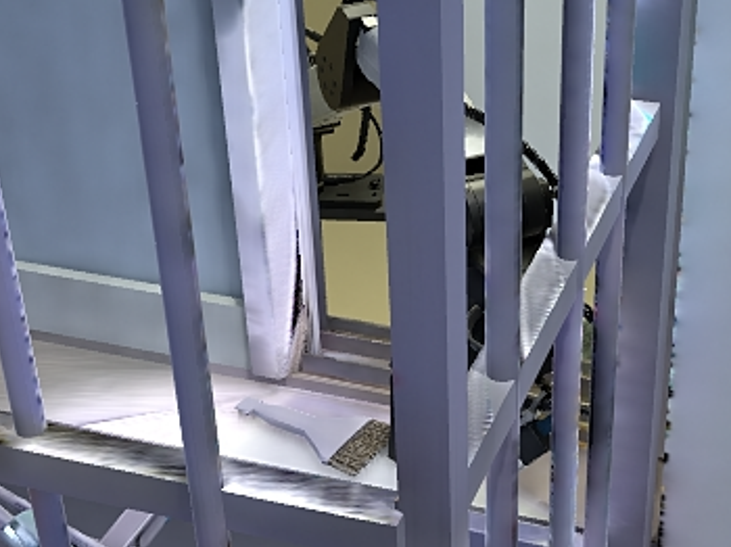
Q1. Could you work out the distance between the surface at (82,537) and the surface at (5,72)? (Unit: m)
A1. Approximately 0.44 m.

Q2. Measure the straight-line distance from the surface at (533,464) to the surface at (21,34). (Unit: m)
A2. approx 0.59 m

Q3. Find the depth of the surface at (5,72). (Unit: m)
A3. About 1.42 m.

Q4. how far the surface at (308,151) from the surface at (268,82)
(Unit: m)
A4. About 0.10 m apart.

